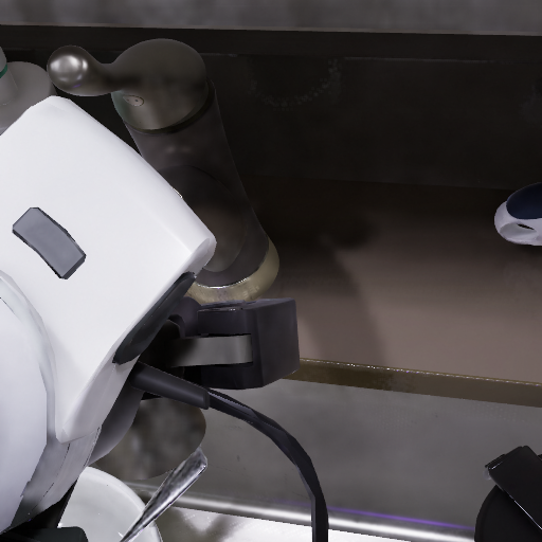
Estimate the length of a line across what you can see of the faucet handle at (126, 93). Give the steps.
Actual span ≈ 3.7 cm
Edges: (126, 50), (126, 121)
Span in the image = 121 − 50 = 71 px
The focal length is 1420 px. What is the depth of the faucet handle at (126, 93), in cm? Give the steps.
Depth = focal length × actual span / span in the image = 1420 × 3.7 / 71 = 74.0 cm
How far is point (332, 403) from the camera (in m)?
0.838
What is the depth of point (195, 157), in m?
0.738
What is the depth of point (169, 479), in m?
0.885
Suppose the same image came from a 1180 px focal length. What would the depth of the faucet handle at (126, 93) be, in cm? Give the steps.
Depth = focal length × actual span / span in the image = 1180 × 3.7 / 71 = 61.5 cm
